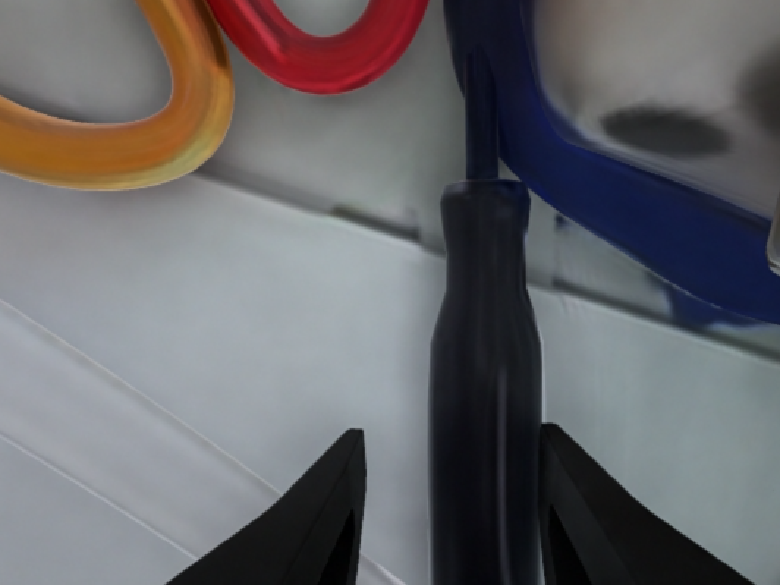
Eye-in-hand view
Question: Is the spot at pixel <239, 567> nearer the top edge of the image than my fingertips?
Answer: No.

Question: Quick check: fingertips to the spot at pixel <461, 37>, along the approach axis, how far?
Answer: 33 mm.

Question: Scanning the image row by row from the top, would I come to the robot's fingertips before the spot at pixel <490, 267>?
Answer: No.

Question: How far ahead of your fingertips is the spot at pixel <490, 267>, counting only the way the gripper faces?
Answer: 11 mm.

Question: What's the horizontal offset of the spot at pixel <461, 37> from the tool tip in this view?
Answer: Right 1 mm.

